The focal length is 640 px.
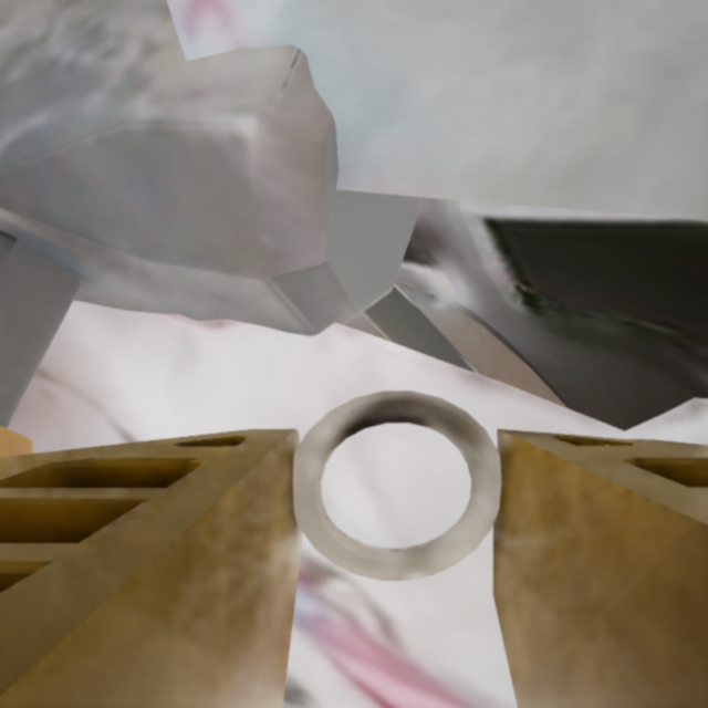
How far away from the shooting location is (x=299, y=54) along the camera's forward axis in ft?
0.197

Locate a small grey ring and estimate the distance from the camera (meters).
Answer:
[475,523], 0.066 meters

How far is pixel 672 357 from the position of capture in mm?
107

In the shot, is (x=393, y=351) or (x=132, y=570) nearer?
(x=132, y=570)

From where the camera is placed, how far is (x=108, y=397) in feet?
0.313

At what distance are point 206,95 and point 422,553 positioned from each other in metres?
0.051

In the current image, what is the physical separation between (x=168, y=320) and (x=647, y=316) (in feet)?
0.254

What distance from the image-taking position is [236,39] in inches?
2.43

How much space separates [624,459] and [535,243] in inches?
3.07

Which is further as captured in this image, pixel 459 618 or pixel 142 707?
pixel 459 618

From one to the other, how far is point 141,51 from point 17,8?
0.023 m

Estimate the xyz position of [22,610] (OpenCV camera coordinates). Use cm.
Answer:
(-1.0, 0.8, 2.0)

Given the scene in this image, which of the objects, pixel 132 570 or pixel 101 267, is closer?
pixel 132 570

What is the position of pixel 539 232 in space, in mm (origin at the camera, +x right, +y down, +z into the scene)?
(34, -22, 115)

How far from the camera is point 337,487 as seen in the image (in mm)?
78

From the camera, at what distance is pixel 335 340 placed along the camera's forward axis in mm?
76

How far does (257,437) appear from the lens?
59 millimetres

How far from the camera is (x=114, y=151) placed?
63 millimetres
